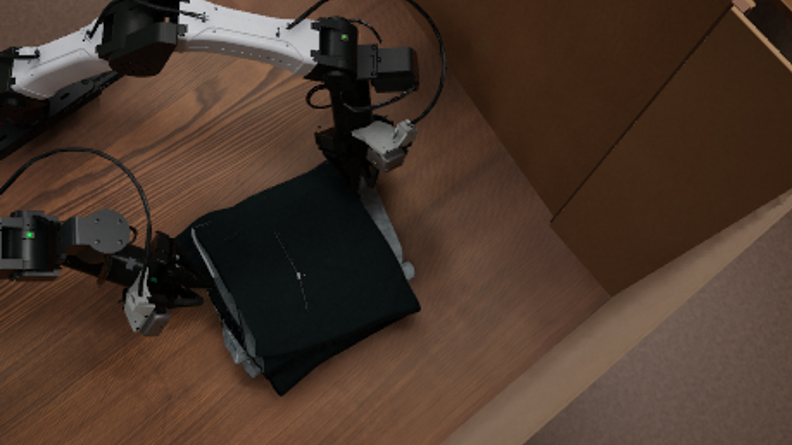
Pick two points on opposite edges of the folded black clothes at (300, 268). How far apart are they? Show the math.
Physical size ~ 25.7 cm
Edges: (222, 317), (376, 222)
Size in pixels = sqrt((376 - 222)**2 + (317 - 222)**2) = 181 px
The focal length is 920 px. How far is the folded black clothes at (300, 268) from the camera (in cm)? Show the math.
Depth = focal length * physical size / size in pixels = 920 * 25.7 / 181 = 130.6 cm
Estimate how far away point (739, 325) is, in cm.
218.5
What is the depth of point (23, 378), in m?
1.319
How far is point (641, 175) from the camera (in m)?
1.059
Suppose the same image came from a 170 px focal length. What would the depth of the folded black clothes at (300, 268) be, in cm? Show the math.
Depth = focal length * physical size / size in pixels = 170 * 25.7 / 181 = 24.1 cm
